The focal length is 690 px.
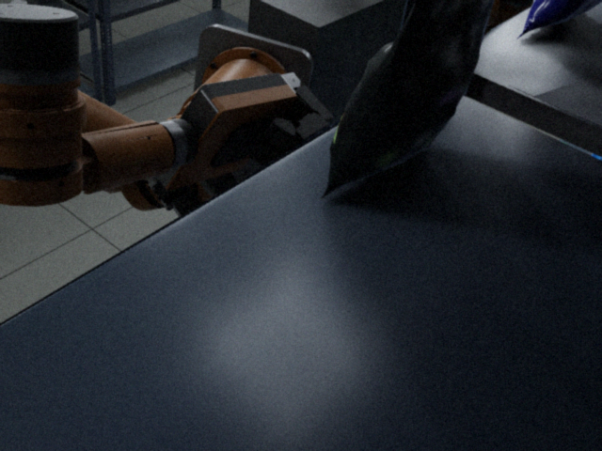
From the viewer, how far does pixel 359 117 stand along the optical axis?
47.1 centimetres

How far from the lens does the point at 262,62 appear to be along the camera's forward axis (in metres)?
1.162

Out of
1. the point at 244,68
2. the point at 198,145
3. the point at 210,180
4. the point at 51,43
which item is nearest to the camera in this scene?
the point at 51,43

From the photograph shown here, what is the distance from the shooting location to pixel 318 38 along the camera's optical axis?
118.2 centimetres

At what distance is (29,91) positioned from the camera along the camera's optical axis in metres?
0.489

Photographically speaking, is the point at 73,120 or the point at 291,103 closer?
the point at 73,120

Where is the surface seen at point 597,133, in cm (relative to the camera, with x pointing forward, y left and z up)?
(66.3, -28.4, 8.8)

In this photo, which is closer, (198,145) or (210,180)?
(198,145)

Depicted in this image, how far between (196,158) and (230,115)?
6.4 cm

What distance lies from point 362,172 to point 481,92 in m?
0.280

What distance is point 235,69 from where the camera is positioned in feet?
3.682

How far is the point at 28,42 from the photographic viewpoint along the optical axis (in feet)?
1.559

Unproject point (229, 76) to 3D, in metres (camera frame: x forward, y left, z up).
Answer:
(1.097, 0.114, 0.236)

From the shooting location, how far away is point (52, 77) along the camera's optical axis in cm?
49.4

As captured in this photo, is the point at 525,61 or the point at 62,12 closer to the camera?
the point at 62,12

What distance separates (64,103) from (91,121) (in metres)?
0.334

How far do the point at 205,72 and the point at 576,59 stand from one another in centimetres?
64.4

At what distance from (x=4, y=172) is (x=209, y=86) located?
0.676 feet

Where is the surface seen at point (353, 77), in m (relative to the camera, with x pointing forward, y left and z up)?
(1.344, -0.101, 0.287)

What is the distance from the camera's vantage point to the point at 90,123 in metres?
0.834

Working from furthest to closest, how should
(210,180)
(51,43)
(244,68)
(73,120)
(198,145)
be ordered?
(244,68) → (210,180) → (198,145) → (73,120) → (51,43)

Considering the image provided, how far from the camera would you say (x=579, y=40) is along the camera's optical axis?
0.806 metres

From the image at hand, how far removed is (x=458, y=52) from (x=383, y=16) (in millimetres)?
899
